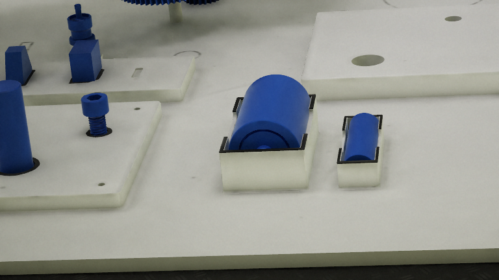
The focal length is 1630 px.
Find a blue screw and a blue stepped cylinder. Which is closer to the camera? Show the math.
Blue screw: at (98, 104), depth ~ 77.8 cm
Blue stepped cylinder: at (82, 30), depth ~ 89.8 cm
Depths: 77.8 < 89.8
Closer: blue screw
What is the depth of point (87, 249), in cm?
69.2
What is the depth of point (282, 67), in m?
0.876
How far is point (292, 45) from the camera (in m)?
0.907
